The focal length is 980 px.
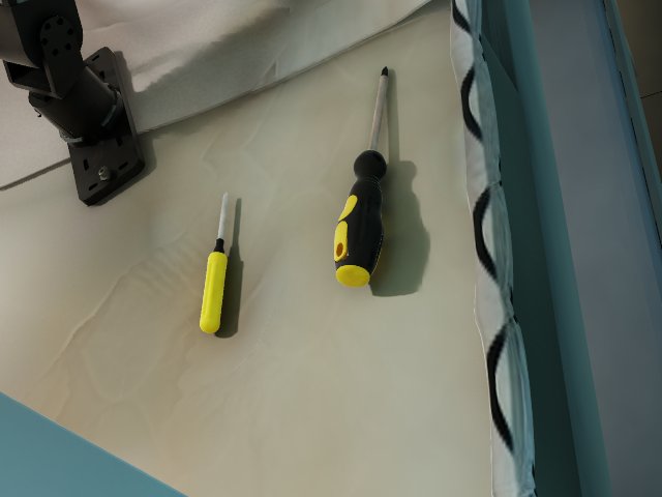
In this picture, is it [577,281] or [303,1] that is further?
[577,281]

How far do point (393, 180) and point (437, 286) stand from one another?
10.6 cm

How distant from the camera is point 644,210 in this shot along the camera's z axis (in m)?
1.953

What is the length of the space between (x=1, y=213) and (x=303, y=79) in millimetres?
349

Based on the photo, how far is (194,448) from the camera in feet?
2.193

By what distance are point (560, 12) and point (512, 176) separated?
5.516ft

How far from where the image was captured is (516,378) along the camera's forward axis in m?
0.570

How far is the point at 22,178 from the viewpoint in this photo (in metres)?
0.978

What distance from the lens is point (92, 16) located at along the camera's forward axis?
3.527ft

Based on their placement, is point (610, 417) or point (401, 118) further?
point (610, 417)

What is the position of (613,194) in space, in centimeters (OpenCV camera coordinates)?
(57.3, -11.0, 197.8)

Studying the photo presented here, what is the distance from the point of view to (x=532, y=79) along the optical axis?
973mm

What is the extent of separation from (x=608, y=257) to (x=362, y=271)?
4.476 ft

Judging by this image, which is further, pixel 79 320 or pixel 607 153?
pixel 607 153

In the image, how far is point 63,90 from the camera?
0.876 meters

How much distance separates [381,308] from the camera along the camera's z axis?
0.653 m

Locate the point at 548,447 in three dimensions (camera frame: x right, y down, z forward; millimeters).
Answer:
(140, 128, 629)
